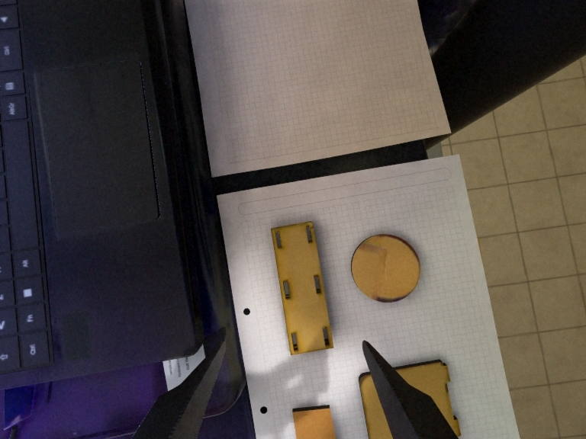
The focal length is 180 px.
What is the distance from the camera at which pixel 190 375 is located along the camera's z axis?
8.0cm

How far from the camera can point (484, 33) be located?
20.0cm

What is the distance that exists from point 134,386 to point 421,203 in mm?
265

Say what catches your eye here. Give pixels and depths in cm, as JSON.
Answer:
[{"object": "laptop stand", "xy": [201, 190], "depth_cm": 14.5}, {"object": "round wooden disc", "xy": [384, 256], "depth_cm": 15.0}, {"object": "dark blue usb plug", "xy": [26, 405], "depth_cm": 12.0}]

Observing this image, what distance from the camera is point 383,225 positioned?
6.12 inches

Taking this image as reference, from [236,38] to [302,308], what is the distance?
9.71 inches

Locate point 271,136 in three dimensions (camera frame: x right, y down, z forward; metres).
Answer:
(-0.019, -0.074, 0.161)

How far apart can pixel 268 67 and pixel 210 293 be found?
0.200 meters

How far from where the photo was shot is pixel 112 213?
0.419ft

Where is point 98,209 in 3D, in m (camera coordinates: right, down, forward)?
(-0.137, -0.007, 0.128)

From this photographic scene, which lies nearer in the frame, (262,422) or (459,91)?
(262,422)

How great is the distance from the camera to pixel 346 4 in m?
0.166

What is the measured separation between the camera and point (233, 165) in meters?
0.159

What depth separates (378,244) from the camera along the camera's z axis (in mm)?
151

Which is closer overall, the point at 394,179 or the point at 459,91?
the point at 394,179

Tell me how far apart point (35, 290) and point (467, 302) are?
322mm

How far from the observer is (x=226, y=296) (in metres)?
0.148
